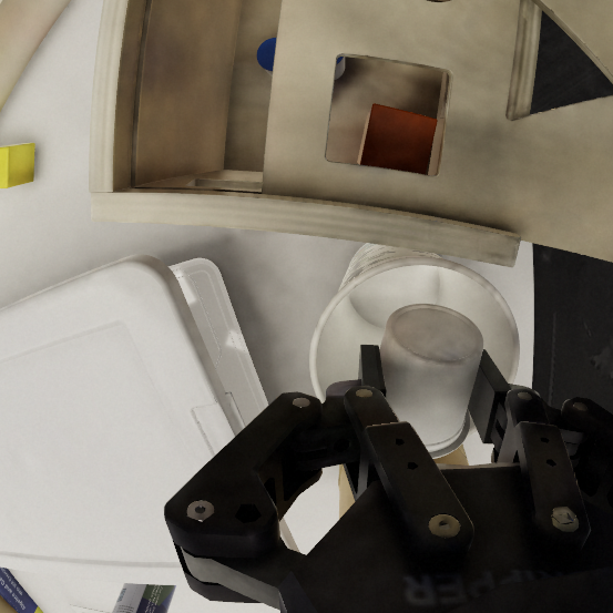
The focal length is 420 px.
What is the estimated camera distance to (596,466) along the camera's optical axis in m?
0.10

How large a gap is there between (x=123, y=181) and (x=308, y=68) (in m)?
0.07

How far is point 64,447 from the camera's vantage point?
0.20 meters

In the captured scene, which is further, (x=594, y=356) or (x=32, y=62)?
(x=594, y=356)

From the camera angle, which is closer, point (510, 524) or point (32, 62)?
point (510, 524)

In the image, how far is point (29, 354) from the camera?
0.576 ft

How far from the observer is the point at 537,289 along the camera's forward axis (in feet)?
3.12

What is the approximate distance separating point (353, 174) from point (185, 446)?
0.447ft

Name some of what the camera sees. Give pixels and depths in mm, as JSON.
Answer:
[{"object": "white plastic bin lid", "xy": [110, 415], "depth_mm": 183}, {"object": "yellow arch block", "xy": [8, 172], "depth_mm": 232}, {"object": "wooden shape sorter", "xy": [441, 26], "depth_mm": 105}]

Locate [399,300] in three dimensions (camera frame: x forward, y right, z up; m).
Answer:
(0.266, 0.060, 0.004)

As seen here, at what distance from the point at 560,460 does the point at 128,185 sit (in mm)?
154

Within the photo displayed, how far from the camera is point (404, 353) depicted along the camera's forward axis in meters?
0.14

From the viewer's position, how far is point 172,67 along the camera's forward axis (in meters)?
0.14

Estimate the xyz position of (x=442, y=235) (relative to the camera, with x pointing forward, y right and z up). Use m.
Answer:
(0.118, 0.039, 0.021)

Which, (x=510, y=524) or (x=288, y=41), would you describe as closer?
(x=510, y=524)

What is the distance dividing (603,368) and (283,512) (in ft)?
4.11

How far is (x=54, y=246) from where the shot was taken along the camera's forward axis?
0.926 ft

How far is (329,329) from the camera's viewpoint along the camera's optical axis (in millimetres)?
201
